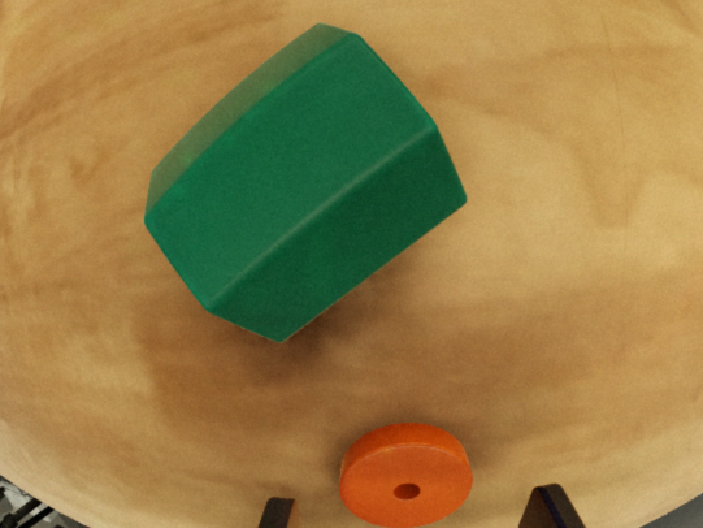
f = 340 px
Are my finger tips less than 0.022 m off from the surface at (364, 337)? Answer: No
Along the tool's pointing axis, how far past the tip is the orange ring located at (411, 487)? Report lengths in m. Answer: Approximately 0.010 m
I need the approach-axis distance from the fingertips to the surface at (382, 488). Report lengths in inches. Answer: Approximately 0.2 in
